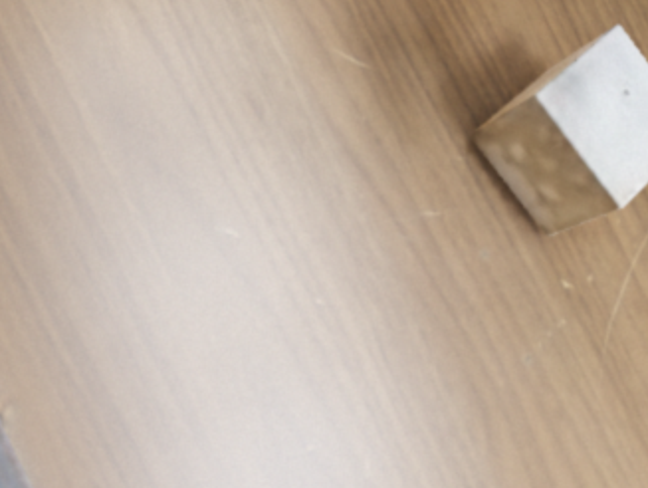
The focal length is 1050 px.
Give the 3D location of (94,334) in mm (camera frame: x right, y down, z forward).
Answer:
(-77, 30, 362)

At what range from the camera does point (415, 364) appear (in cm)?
40.0

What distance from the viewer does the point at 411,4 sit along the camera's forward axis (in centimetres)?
43.1

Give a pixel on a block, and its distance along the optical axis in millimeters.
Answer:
(615, 137), 388 millimeters

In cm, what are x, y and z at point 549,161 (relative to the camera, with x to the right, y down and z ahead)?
(8.7, -3.2, 39.7)

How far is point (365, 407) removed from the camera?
0.390 metres

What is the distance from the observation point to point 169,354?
369mm

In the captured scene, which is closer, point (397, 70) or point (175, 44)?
point (175, 44)

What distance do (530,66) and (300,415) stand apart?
0.594 ft

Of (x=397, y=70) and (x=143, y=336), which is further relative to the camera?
(x=397, y=70)

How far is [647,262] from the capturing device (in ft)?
1.466

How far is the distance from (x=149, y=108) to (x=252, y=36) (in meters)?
0.051

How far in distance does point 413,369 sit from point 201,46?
145 millimetres

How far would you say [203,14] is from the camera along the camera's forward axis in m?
0.399

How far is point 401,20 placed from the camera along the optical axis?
428 millimetres

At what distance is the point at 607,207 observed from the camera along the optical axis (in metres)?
0.388

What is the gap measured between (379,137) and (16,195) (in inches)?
5.39
